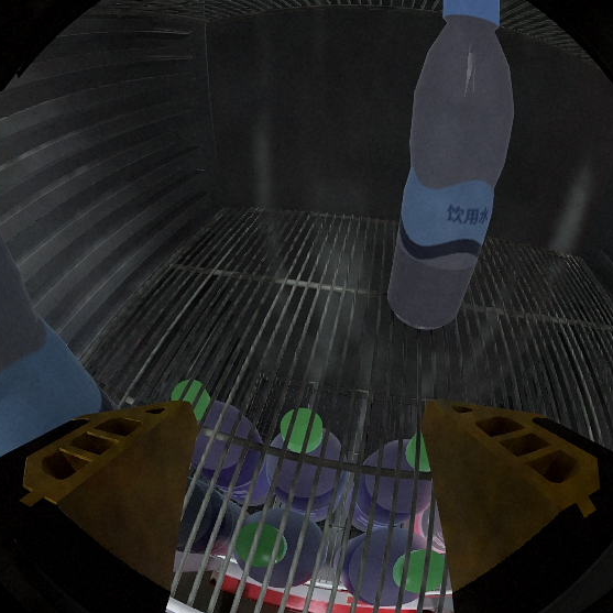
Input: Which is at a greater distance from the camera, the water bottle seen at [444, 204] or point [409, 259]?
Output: Probably point [409, 259].
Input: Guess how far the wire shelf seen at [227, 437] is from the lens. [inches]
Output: Its depth is about 5.9 in.
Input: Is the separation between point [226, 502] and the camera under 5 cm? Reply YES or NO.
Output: NO
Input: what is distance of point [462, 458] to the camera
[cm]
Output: Somewhere near 6.3 cm.
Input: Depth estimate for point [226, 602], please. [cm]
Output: Approximately 60.3 cm.
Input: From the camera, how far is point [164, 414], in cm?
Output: Looks like 7.7 cm.
